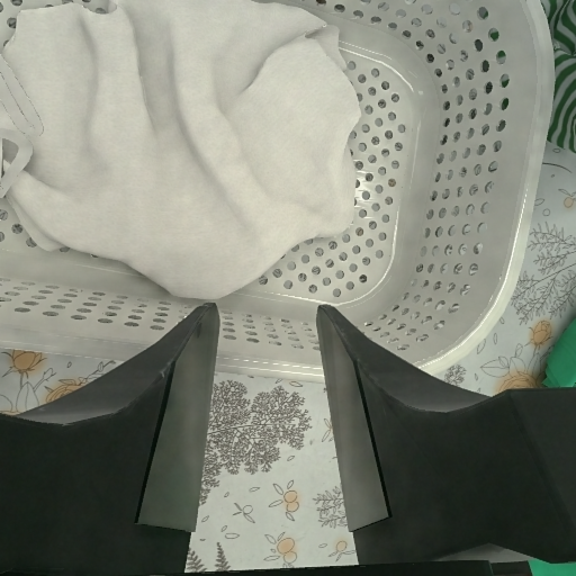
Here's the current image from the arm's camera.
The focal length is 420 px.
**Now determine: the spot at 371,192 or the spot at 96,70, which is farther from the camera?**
The spot at 371,192.

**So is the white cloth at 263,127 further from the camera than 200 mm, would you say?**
yes

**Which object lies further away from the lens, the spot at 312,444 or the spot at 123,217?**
The spot at 312,444 is further away.

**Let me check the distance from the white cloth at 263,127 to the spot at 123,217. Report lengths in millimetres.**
roughly 106 mm

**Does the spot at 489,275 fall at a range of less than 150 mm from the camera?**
no

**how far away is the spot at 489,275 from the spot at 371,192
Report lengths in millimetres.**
103 mm or so.

